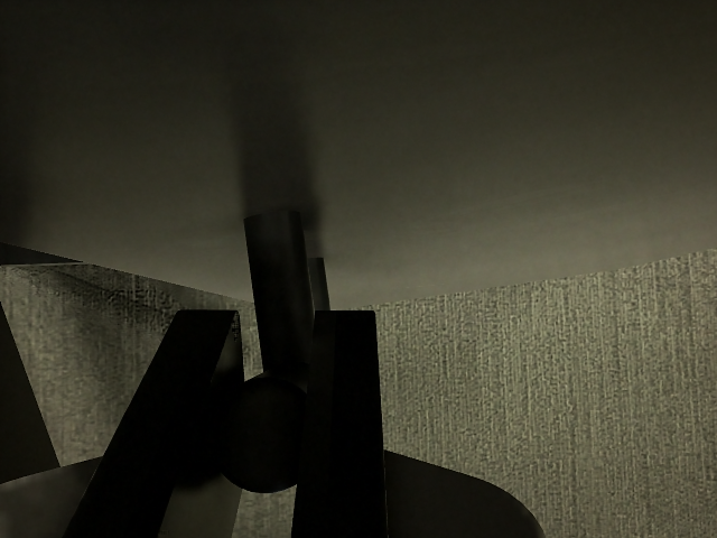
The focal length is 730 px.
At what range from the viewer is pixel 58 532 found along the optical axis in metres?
0.056

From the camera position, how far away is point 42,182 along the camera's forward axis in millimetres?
74

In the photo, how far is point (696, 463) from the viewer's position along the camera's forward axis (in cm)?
79.6

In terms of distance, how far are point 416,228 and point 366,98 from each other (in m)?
0.095

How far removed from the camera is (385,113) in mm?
68

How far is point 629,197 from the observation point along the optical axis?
15.8 centimetres

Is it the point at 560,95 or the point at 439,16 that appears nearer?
the point at 439,16

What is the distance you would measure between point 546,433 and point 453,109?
77.9 centimetres

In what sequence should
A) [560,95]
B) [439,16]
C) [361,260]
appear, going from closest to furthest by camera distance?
[439,16], [560,95], [361,260]

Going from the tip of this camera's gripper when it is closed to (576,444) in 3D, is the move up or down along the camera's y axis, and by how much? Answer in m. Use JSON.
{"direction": "down", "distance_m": 0.177}

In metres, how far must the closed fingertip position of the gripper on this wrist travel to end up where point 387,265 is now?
0.159

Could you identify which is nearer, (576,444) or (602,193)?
(602,193)

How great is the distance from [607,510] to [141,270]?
0.752 meters

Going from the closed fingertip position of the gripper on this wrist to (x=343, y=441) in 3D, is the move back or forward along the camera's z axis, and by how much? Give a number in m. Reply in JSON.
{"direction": "back", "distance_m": 0.028}

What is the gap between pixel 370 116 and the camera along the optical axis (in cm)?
6.8

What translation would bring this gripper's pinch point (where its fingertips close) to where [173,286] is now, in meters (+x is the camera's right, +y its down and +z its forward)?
(-0.195, 0.005, 0.719)

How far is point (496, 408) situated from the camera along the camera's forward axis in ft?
2.624

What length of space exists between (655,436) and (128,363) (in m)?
0.582

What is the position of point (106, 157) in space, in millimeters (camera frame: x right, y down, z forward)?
(-24, -10, 69)

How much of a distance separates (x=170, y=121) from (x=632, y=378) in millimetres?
817

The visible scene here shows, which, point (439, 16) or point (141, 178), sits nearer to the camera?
point (439, 16)

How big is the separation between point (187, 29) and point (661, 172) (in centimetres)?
10.5

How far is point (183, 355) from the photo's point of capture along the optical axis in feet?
0.244

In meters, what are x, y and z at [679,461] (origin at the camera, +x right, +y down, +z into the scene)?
(0.349, 0.209, 0.796)

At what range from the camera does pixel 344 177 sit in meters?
0.094

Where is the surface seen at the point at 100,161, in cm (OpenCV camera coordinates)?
(-2.5, -1.0, 7.0)

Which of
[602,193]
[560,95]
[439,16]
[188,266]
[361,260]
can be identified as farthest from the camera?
[361,260]
